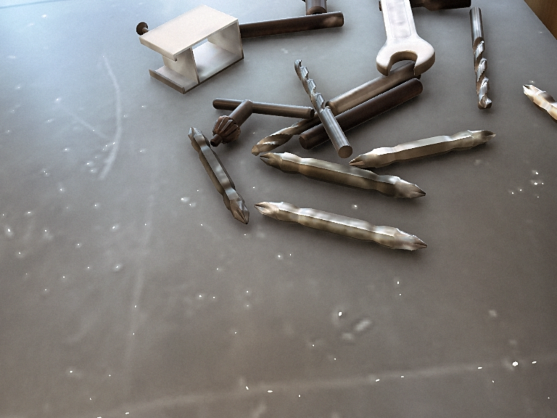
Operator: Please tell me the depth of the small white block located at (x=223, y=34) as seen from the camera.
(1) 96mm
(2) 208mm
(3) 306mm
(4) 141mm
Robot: (3)
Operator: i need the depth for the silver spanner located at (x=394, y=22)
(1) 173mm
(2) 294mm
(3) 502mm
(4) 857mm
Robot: (2)
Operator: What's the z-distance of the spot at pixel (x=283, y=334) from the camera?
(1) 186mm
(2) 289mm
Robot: (1)
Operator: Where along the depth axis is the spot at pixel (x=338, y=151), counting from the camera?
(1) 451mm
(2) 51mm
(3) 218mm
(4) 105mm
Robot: (3)
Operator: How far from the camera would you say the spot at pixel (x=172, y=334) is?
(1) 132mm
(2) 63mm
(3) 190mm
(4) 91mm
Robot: (3)
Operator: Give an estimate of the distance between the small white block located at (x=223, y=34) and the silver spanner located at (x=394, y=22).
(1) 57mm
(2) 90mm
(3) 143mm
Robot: (2)
